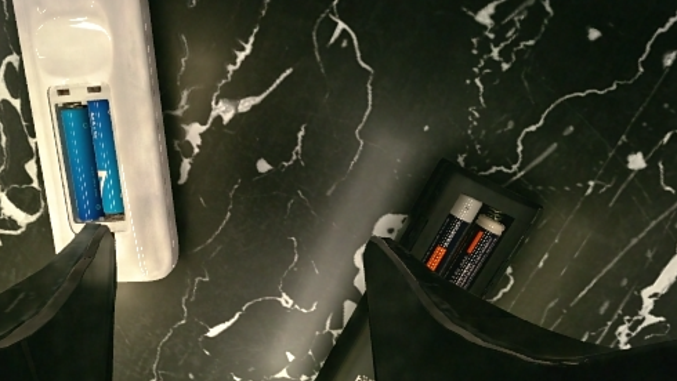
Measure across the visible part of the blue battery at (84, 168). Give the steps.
Actual size ~ 4.2 cm
Opposite edges: (74, 109), (93, 219)
Apparent size = sqrt((93 - 74)**2 + (219 - 109)**2) = 112 px
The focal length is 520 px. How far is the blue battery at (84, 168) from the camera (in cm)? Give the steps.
Distance from the camera = focal length * actual size / apparent size = 520 * 4.2 / 112 = 19.5 cm
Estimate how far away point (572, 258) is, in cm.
19.8
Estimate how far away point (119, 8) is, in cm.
18.4
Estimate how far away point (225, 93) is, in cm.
20.3
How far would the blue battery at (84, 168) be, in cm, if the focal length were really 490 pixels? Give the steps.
Distance from the camera = focal length * actual size / apparent size = 490 * 4.2 / 112 = 18.4 cm
